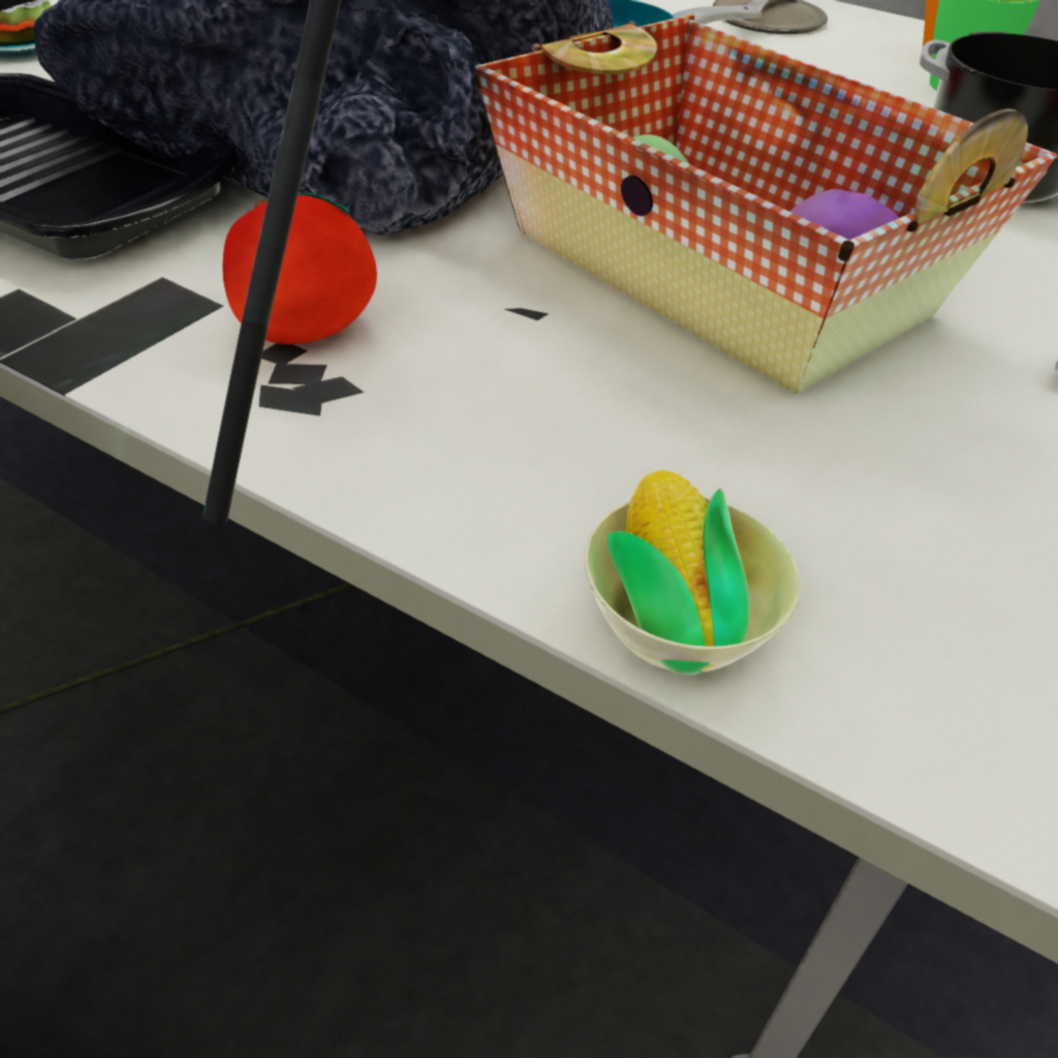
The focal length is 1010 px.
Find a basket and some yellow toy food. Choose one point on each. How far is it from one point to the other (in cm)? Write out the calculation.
Basket: at (665, 215), depth ≈ 52.6 cm
Yellow toy food: at (679, 593), depth ≈ 36.4 cm
Offset in the image plane ≈ 18.8 cm
Depth offset = 52.6 − 36.4 = 16.2 cm
Total distance = √(offset in the image plane² + depth offset²) = √(18.8² + 16.2²) = 24.8 cm
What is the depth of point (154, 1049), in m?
1.007
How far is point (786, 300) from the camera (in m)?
0.495
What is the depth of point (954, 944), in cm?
112.8
